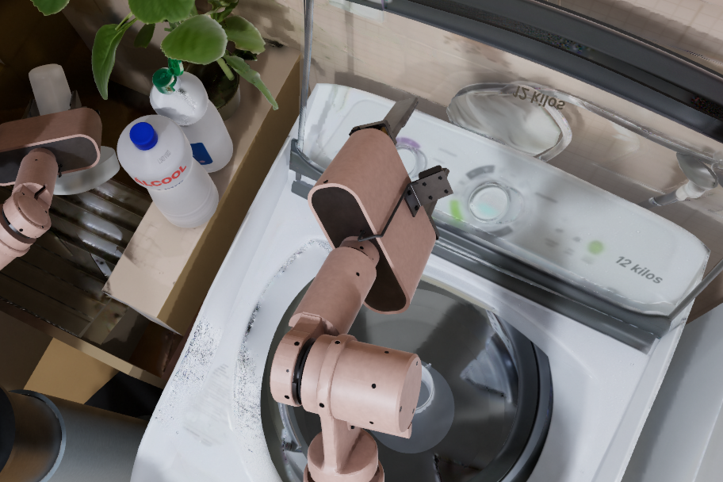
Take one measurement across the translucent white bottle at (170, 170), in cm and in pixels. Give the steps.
Actual size: about 7.4 cm
Opposite edges: (145, 187), (192, 156)
Size in pixels = sqrt((192 - 145)^2 + (187 - 156)^2) = 56 px
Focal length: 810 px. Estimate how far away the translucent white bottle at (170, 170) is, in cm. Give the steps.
Distance from the camera = focal length * actual size / size in pixels = 810 * 7.4 / 56 = 107.0 cm
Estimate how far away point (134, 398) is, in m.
2.136
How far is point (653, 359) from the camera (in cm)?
112.7
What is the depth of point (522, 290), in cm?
117.5
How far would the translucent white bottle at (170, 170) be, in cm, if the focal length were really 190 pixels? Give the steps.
Distance from the camera = focal length * actual size / size in pixels = 190 * 7.4 / 56 = 25.1 cm
